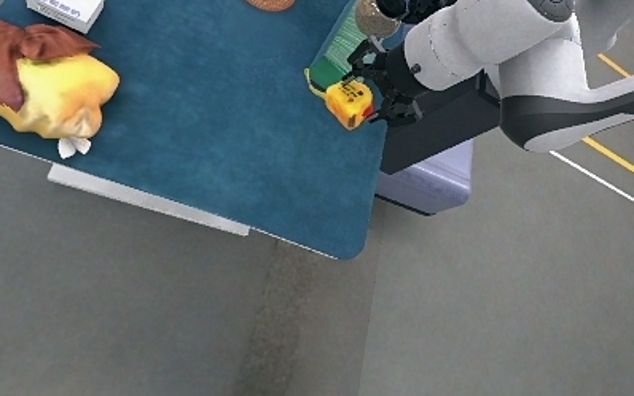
The z-distance from the camera to point <313, 194> is 0.89 meters.
The camera depth at the yellow tape measure located at <356, 100> is 0.67 meters.
In this image, the depth of point <418, 385> is roughly 1.73 meters.
The camera sees point <469, 220> at a depth of 2.02 meters.
From point <418, 385> to point <282, 369> it is 0.55 meters.
From the lens, point <277, 62> is about 0.92 meters away.
The vector from the yellow tape measure located at <356, 100> to point <277, 62> has a length of 0.31 meters.
